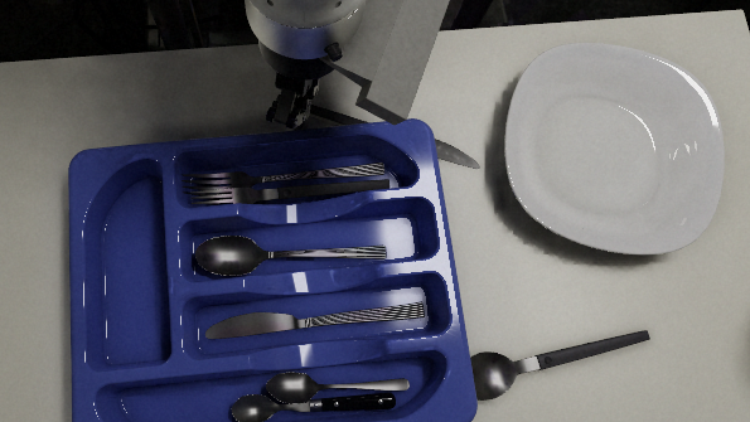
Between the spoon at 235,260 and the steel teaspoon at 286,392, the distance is 5.2 inches.
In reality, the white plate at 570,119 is 8.3 inches wide.
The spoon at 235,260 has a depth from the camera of 24.2 inches.
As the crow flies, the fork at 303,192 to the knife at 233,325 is 5.7 inches.
